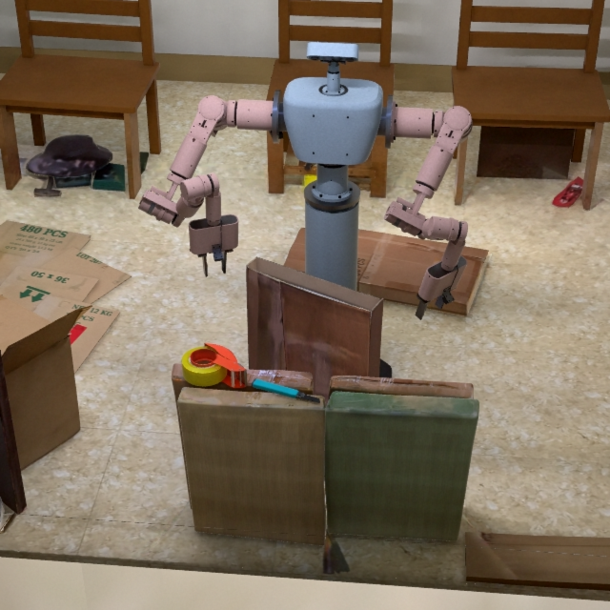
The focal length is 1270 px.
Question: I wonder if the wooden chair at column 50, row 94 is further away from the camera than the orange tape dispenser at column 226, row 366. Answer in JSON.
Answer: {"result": true}

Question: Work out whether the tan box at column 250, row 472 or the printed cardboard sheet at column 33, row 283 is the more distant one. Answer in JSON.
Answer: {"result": "printed cardboard sheet"}

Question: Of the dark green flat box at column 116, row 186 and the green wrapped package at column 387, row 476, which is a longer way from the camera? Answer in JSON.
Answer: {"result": "dark green flat box"}

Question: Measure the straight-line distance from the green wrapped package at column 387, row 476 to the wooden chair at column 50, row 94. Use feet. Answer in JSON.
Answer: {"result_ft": 8.8}

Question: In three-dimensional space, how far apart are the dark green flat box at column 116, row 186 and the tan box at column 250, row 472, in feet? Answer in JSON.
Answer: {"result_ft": 7.8}

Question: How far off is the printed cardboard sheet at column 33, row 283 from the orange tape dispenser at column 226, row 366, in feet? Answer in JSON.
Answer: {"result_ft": 5.9}

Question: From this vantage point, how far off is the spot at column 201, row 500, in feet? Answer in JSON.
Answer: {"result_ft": 12.8}

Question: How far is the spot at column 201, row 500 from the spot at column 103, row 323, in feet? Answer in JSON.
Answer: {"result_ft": 4.1}

